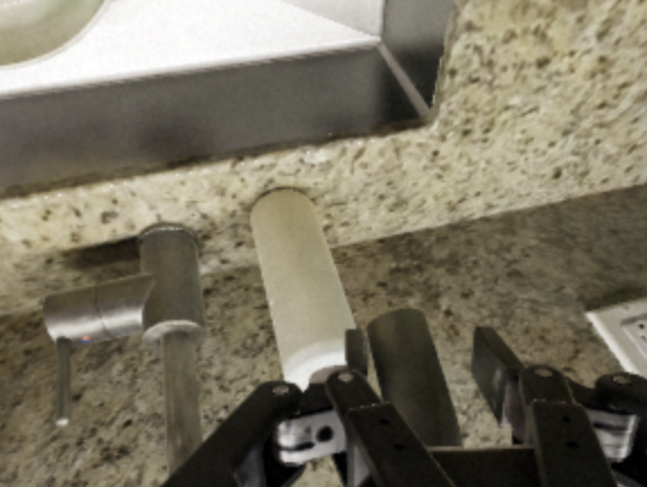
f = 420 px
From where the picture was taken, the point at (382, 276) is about 16.9 inches away.
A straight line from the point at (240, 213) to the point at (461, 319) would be 9.0 inches long.
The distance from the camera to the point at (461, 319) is 15.4 inches.
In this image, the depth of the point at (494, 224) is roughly 18.7 inches.
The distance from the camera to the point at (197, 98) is 16.8 inches.
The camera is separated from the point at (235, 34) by 17.7 inches.
